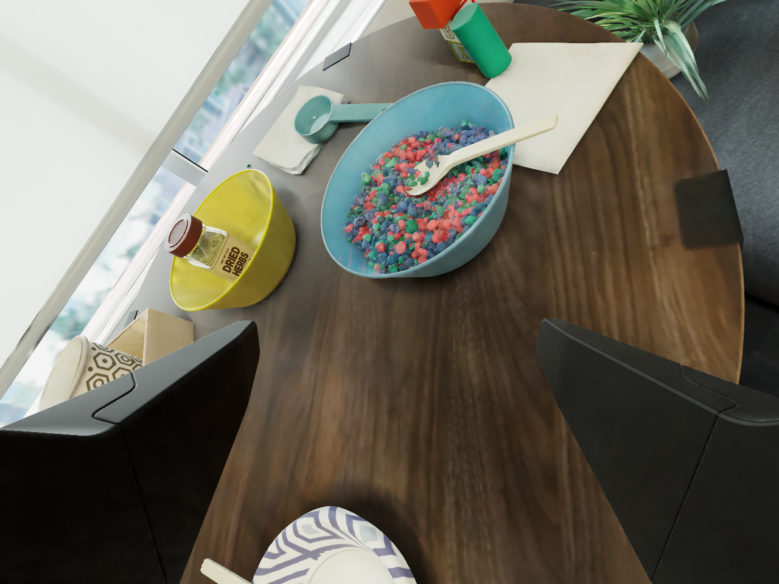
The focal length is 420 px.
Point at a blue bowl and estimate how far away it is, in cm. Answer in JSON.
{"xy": [419, 106], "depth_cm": 36.4}
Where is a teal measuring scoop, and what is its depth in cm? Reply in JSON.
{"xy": [314, 125], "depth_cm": 55.0}
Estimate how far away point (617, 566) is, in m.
0.219
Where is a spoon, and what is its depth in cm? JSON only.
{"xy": [490, 146], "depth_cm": 28.5}
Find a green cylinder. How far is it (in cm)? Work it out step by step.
Pixel: (478, 27)
Endpoints: (460, 10), (502, 72)
Size in pixels = √((502 − 460)² + (72 − 10)²) = 75 px
Actual size ≈ 6.5 cm
Depth = focal length × actual size ÷ size in pixels = 420 × 6.5 ÷ 75 = 36.4 cm
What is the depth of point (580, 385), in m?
0.091
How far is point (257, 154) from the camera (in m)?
0.599
